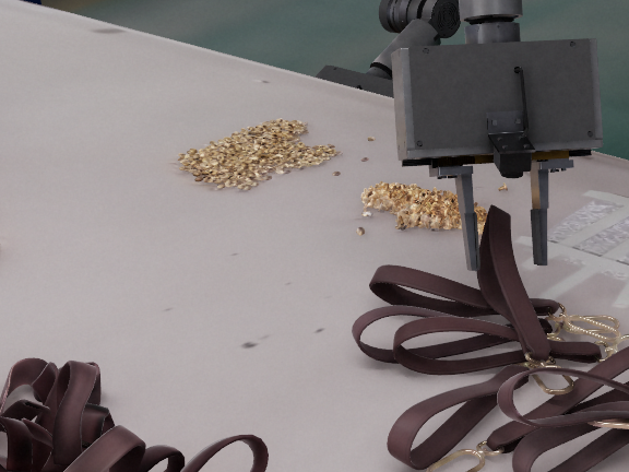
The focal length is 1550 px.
Operator: Range to the point at (521,320)? No need to be exact.
Robot: approximately 114 centimeters
Operator: Tell me how far into the scene the brown loop strap at (503,274) sits, measured from the camera. No need to be exact.
Robot: approximately 117 centimeters
Operator: What's the depth of the point at (584,119) in this frame? No need to be exact.
Robot: approximately 116 centimeters
Operator: From the camera's point of view, how much farther is the point at (392,95) than the point at (481,221)? No need to be exact.
Robot: approximately 51 centimeters
Operator: The brown loop strap at (503,274) from the point at (95,471), distance? No need to be exact.
Robot: approximately 38 centimeters
